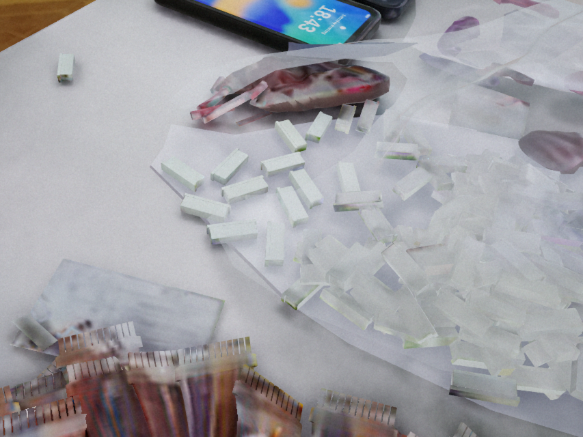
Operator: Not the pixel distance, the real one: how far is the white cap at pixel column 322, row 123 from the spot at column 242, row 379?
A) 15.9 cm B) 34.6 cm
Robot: A) 15.9 cm
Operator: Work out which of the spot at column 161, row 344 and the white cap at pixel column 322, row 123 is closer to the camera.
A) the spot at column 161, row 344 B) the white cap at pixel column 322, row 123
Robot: A) the spot at column 161, row 344
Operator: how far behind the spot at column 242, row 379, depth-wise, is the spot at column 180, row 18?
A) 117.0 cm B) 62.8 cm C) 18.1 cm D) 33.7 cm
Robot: C) 18.1 cm
